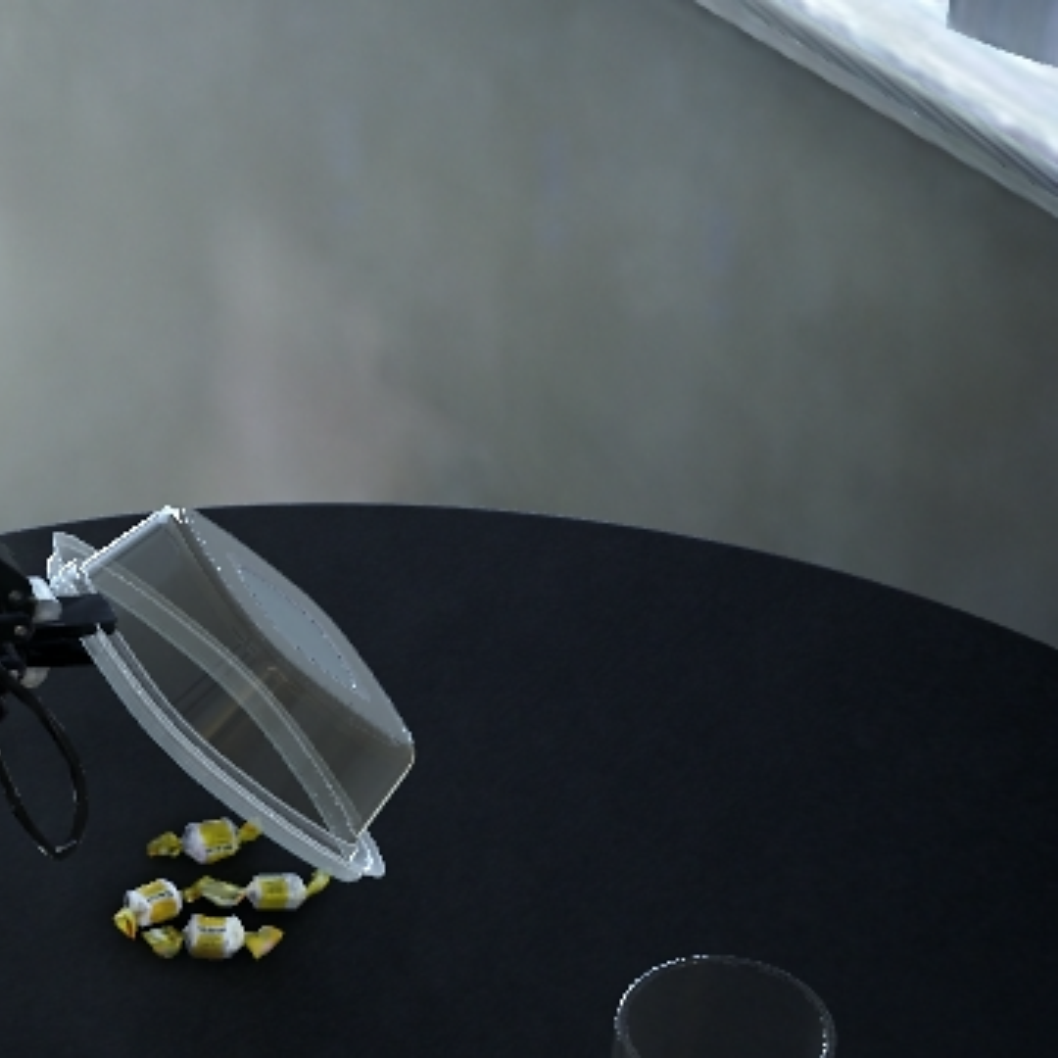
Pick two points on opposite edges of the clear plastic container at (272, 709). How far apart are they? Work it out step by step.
Physical span ~ 16.3 cm
Endpoints: (108, 545), (377, 813)
Span in the image = sqrt((377 - 108)**2 + (813 - 545)**2) = 380 px
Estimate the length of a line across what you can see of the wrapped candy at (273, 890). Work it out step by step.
Physical span ~ 5.2 cm
Endpoints: (203, 894), (320, 888)
Span in the image = sqrt((320 - 203)**2 + (894 - 888)**2) = 117 px
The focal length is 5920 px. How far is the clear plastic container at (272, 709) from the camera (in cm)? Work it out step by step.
Depth = focal length * physical span / span in the image = 5920 * 16.3 / 380 = 253.9 cm
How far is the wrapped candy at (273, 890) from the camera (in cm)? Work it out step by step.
Depth = focal length * physical span / span in the image = 5920 * 5.2 / 117 = 263.1 cm
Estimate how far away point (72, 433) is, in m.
3.69
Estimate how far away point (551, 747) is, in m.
2.71
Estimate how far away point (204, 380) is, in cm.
354.8
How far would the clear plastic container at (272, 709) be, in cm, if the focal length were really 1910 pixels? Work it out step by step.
Depth = focal length * physical span / span in the image = 1910 * 16.3 / 380 = 81.9 cm
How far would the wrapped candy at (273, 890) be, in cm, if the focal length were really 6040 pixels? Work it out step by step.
Depth = focal length * physical span / span in the image = 6040 * 5.2 / 117 = 268.4 cm
